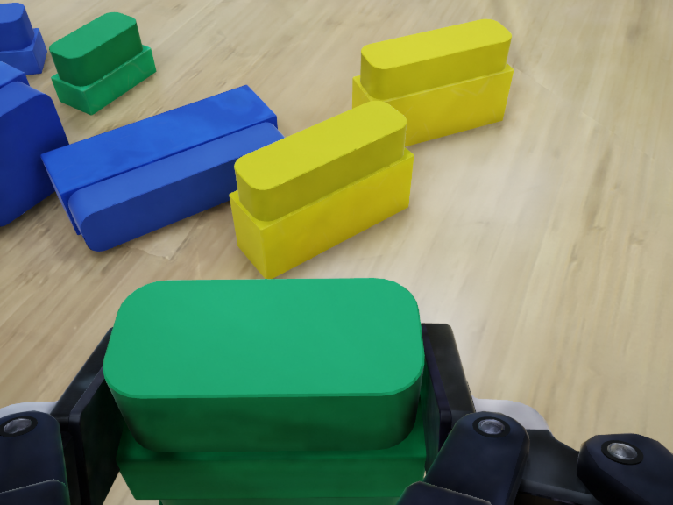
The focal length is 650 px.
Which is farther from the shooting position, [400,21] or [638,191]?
[400,21]

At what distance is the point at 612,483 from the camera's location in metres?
0.091

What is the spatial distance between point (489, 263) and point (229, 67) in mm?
247

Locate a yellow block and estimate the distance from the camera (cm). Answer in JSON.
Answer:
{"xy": [445, 66], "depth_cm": 37.7}

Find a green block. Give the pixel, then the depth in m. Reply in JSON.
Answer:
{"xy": [251, 376], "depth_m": 0.118}

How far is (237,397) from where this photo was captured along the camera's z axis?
0.115 meters

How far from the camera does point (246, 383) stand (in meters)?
0.117

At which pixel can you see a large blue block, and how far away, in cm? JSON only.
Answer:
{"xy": [198, 146], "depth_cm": 36.2}

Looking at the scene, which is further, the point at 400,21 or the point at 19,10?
the point at 400,21

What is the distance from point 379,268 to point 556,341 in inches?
3.68

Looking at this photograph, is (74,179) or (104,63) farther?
(104,63)

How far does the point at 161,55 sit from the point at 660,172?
1.148 feet

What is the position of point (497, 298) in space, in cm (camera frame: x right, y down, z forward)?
(8.1, 2.3, 32.7)

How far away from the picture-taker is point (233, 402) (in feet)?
0.383

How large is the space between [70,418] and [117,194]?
0.793ft

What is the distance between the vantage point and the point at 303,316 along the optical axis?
0.127 metres

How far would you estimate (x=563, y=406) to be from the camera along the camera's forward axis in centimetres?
28.6

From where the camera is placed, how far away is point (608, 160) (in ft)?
1.309

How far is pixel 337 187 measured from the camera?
324 mm

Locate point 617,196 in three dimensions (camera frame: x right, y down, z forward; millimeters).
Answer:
(162, -32, 377)
